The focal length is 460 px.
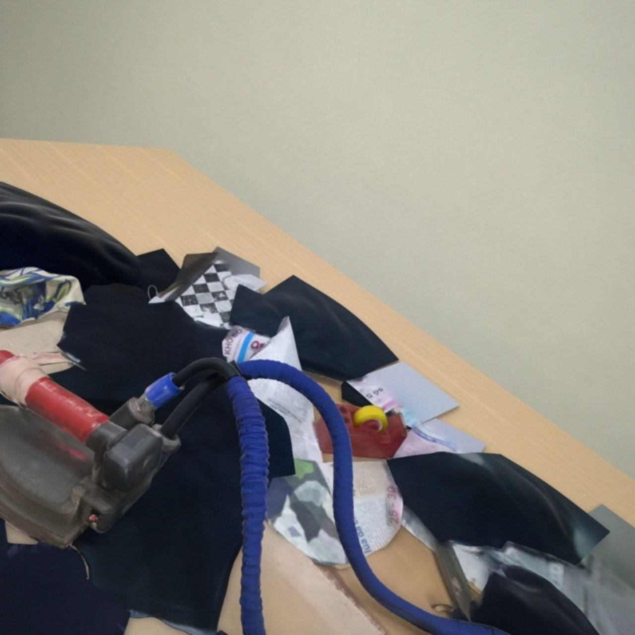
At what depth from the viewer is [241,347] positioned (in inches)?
28.33

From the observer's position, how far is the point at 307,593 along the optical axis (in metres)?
0.501

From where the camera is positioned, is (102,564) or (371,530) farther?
(371,530)

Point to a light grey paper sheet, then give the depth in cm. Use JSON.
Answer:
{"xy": [434, 402], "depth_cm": 87.1}

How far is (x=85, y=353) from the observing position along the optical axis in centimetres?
64.9

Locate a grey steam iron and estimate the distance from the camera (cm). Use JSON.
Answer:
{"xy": [44, 467], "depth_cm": 46.7}

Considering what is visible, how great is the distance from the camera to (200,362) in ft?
1.578

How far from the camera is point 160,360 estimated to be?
678 mm

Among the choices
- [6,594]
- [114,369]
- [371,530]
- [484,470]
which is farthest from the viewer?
[484,470]

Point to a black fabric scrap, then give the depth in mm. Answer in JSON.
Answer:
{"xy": [488, 512], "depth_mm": 656}

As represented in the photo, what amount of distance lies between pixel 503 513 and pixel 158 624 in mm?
475

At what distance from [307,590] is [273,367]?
245mm

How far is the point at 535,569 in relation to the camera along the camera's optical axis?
638 mm

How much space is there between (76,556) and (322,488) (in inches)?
11.60

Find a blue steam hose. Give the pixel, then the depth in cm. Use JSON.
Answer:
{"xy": [249, 417], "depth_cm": 41.7}

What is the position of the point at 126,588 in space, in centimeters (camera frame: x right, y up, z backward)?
(-18.3, -26.0, -44.5)

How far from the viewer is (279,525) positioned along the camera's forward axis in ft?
1.817

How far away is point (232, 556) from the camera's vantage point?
504mm

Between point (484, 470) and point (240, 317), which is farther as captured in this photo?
point (240, 317)

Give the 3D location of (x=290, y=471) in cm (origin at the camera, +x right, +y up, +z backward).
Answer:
(-3.6, -20.3, -61.3)

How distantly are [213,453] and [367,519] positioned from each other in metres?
0.220
